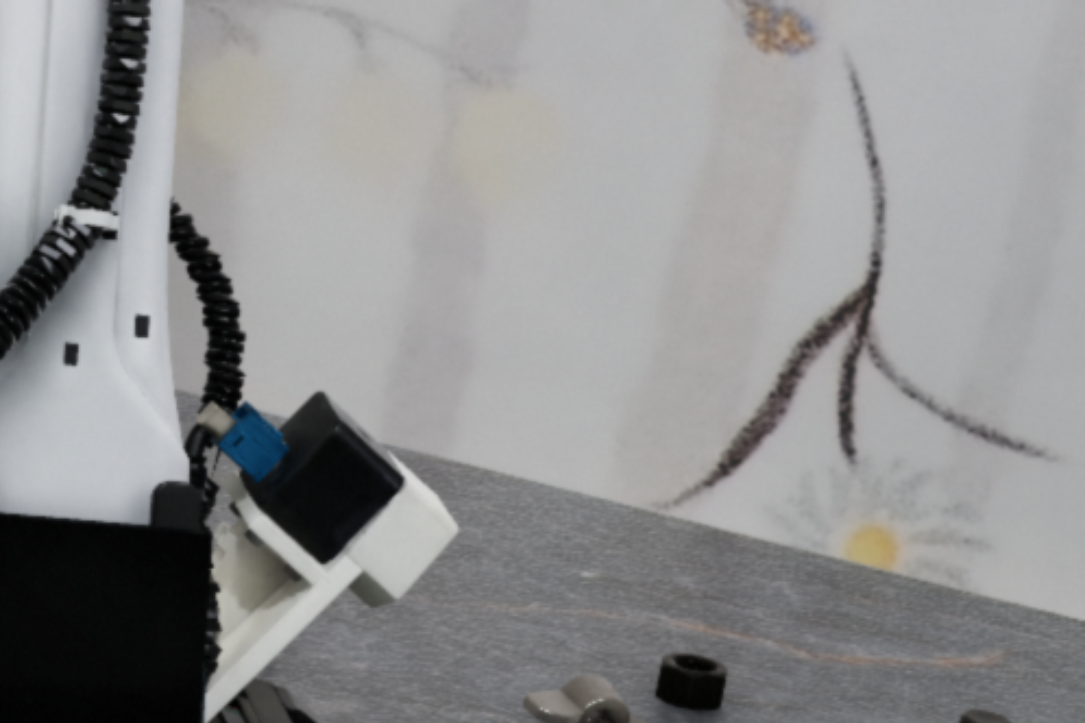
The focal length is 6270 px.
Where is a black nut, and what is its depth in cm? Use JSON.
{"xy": [706, 687], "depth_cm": 195.2}
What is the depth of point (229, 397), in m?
1.615
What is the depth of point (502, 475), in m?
2.184
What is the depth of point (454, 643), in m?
1.982
